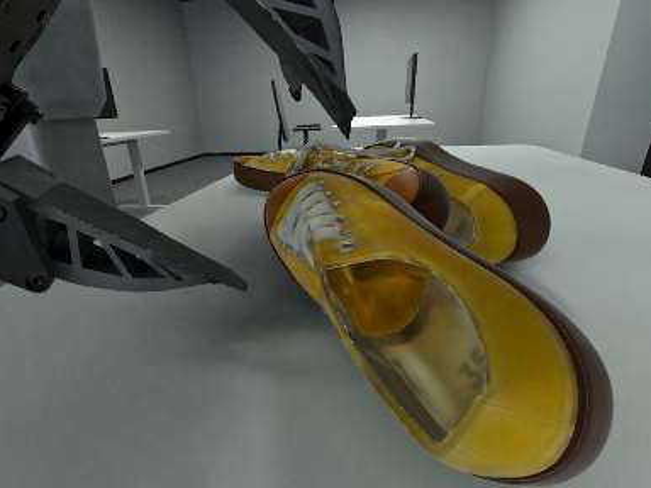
Planning a pinch grasp on the yellow sneaker at (394,270): how wide is it? about 62 millimeters
How long is the yellow sneaker at (394,270) in reality? about 206 millimeters
